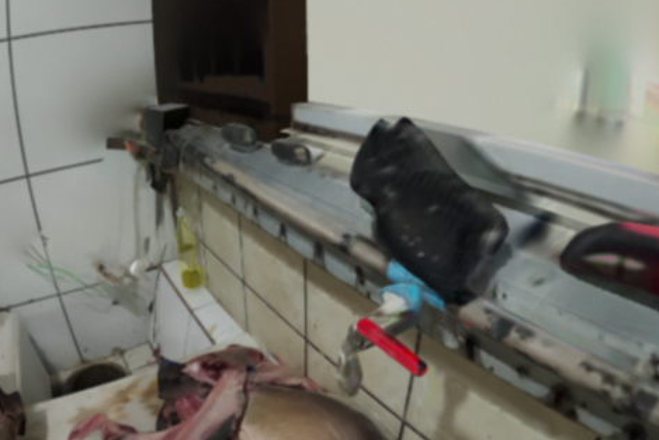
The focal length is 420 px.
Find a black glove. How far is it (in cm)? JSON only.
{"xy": [410, 177], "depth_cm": 35.7}
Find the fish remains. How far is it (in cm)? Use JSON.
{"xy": [224, 367], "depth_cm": 78.4}
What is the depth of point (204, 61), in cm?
80.3
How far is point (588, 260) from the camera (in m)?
0.246
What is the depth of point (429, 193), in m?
0.338
